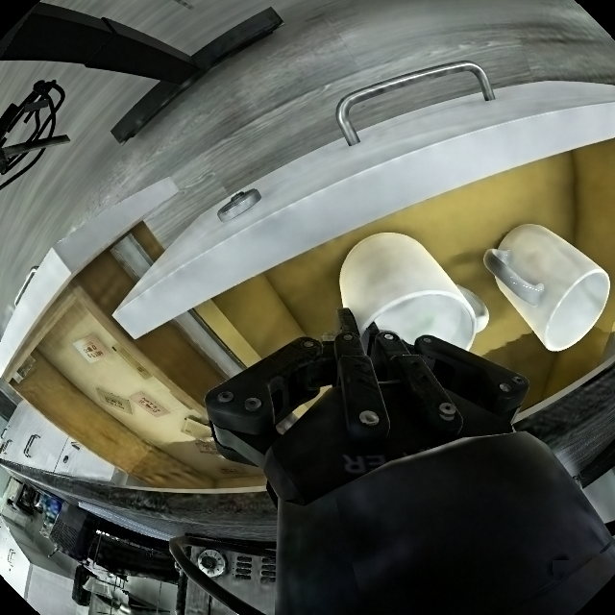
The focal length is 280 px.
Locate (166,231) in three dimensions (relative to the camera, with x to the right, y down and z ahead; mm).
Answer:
(-524, -284, 928)

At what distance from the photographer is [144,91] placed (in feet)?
2.020

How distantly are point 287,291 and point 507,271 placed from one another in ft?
0.569

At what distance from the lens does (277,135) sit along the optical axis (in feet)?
2.459

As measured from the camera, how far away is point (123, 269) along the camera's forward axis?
179mm

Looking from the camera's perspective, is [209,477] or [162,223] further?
[162,223]

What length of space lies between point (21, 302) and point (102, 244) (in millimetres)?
78

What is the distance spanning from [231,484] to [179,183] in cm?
91.2

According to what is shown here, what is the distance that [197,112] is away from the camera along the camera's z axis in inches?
27.07

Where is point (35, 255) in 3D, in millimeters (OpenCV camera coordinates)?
(-1391, -267, 933)

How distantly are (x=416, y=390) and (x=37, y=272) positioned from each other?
195 millimetres

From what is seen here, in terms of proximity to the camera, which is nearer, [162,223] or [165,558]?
[165,558]

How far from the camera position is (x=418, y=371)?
94 millimetres

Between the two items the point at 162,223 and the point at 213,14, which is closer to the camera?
the point at 213,14

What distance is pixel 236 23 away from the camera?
1.679 ft

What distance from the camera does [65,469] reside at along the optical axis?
441 mm

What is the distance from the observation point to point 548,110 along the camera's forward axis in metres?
0.064
